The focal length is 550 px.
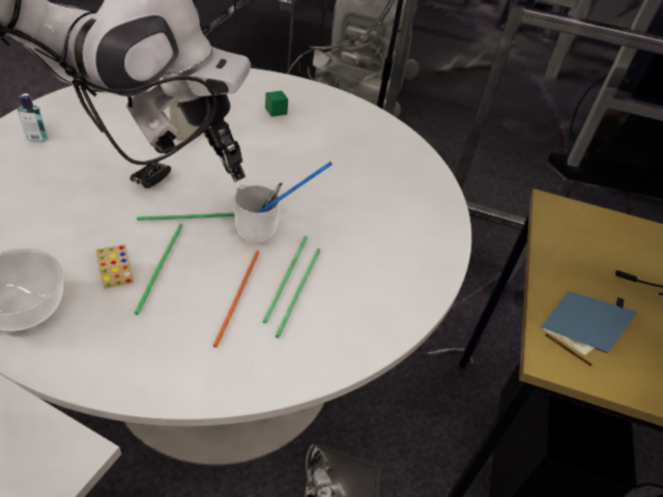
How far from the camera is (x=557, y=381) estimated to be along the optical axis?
1004mm

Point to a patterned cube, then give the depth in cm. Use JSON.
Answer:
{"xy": [117, 256], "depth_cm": 102.7}

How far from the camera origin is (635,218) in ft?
4.558

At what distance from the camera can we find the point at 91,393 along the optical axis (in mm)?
882

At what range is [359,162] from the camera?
1431 mm

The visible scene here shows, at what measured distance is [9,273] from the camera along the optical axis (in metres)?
0.988

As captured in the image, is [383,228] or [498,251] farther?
[498,251]

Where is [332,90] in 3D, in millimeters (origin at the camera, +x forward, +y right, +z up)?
(1687, 2, 481)

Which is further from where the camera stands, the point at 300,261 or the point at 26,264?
the point at 300,261

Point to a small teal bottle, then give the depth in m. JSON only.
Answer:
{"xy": [33, 121], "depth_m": 1.296}

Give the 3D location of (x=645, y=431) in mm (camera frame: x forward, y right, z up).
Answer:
(1804, 1024, -595)

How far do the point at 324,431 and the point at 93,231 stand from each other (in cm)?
92.2

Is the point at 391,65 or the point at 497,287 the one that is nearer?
the point at 497,287

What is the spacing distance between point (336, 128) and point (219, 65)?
785 millimetres

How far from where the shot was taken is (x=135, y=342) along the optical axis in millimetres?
961

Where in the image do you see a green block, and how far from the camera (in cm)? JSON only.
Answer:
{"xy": [275, 101], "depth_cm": 151.0}

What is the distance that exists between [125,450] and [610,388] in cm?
126.2

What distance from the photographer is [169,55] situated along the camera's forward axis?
706 mm

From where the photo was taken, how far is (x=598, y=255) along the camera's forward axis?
1.271m

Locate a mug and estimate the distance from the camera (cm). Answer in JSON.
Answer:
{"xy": [247, 208], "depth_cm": 118.4}

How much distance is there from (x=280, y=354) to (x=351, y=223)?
15.50 inches
